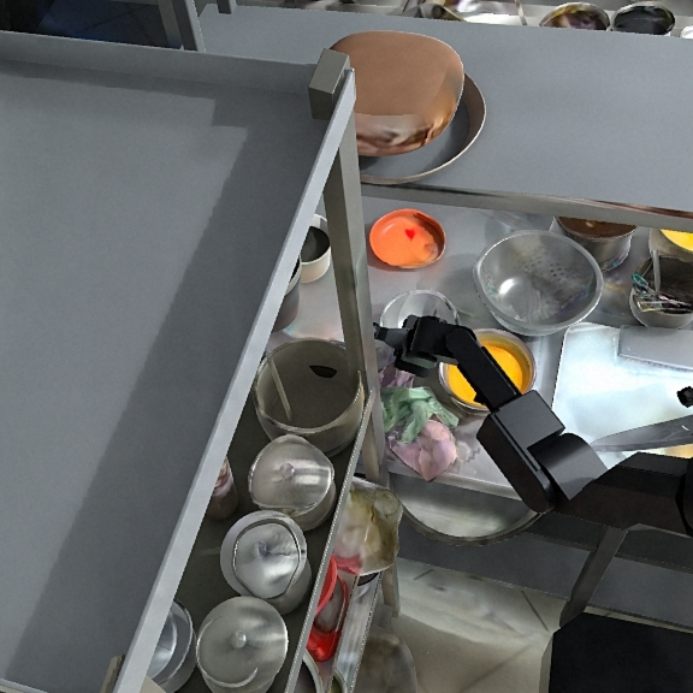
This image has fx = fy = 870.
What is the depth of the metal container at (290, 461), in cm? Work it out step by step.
True size ≈ 12.7 cm
Opposite edges: (255, 458), (335, 502)
Apparent size = √((335 - 255)² + (502 - 458)²) = 91 px
Distance = focal length · true size / apparent size = 870 · 12.7 / 91 = 121.4 cm
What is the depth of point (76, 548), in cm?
60.7
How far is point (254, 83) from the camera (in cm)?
85.5
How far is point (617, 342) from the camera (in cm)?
163.0
